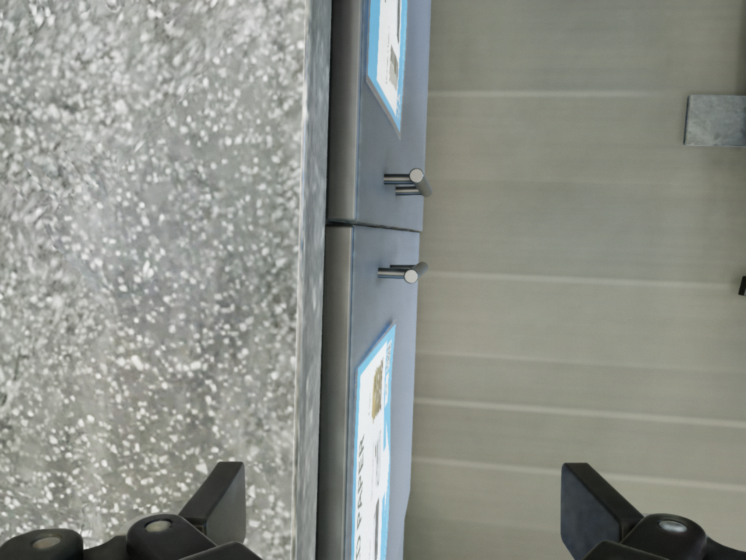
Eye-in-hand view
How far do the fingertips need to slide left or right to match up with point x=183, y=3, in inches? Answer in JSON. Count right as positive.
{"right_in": -2.9}

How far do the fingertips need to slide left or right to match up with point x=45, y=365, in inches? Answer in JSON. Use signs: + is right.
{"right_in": -5.1}

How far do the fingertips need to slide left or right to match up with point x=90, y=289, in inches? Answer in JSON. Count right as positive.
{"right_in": -4.3}

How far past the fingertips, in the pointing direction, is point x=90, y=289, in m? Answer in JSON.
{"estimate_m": 0.045}

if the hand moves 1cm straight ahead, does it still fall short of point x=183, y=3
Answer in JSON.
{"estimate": true}

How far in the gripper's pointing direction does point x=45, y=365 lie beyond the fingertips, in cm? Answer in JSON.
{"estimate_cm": 4.8}

